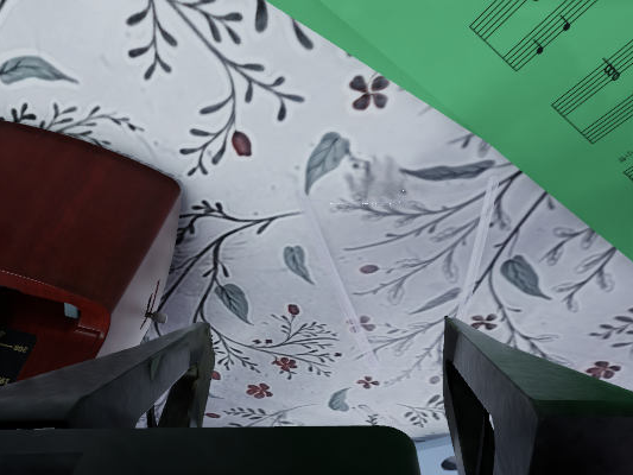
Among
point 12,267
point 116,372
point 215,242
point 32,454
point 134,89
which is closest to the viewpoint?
point 32,454

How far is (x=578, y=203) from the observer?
0.709 feet

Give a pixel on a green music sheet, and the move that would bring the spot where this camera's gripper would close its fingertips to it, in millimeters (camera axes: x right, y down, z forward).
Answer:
(324, 25), offset (0, -100, 18)

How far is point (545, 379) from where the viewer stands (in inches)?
3.74

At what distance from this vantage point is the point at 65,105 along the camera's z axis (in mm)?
212

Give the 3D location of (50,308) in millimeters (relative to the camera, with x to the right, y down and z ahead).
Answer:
(-94, 25, 199)

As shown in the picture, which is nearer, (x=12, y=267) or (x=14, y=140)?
(x=12, y=267)

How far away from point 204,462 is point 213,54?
5.96 inches

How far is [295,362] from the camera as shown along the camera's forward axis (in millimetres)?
316

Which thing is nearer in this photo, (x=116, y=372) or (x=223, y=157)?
(x=116, y=372)

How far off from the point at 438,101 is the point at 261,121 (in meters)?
0.07

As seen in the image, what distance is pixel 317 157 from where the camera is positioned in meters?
0.22

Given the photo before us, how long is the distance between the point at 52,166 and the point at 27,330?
0.06 metres

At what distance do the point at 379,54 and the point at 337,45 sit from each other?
0.01m

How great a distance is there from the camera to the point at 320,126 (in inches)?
8.16

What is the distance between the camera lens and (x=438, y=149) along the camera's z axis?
0.685ft

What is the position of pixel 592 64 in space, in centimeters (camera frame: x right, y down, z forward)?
(9.0, -5.7, 17.7)

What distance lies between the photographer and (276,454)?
76mm
